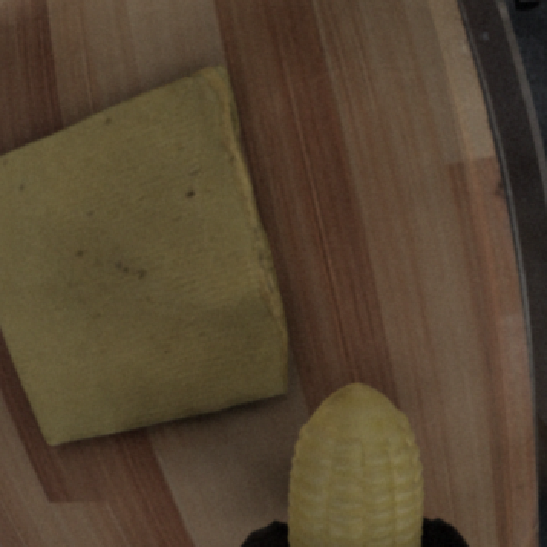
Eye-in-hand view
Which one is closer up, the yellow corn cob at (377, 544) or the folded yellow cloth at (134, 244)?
yellow corn cob

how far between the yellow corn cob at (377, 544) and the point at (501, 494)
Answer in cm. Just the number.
10.1

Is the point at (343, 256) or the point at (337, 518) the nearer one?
point at (337, 518)

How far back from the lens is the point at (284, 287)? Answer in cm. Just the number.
15.4

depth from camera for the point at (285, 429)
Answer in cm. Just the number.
16.3

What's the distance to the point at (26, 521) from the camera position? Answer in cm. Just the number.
18.5

